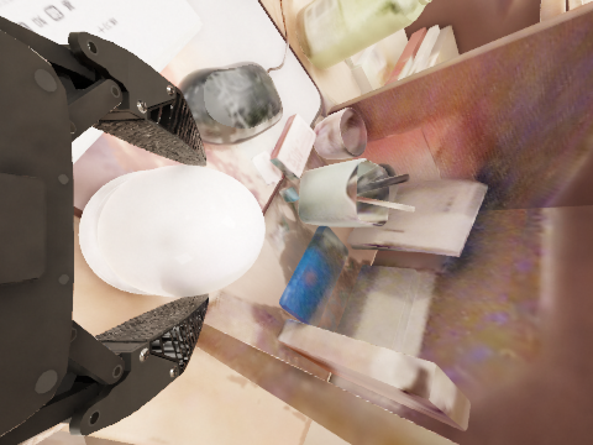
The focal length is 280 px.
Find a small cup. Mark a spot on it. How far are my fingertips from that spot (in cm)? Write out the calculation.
Where the fingertips would meet: at (210, 229), depth ≈ 19.5 cm
Small cup: at (334, 139), depth ≈ 34.5 cm
Forward = object depth - fingertip depth = 34.5 - 19.5 = 15.0 cm
Right of the fingertips ≈ 9.3 cm
Down from the fingertips ≈ -11.0 cm
Distance = √(forward² + right² + down²) = √(15.0² + 9.3² + (-11.0)²) = 20.8 cm
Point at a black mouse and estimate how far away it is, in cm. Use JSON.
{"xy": [226, 118], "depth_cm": 24.5}
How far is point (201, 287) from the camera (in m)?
0.151
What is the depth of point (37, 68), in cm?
6.0
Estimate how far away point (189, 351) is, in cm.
14.4
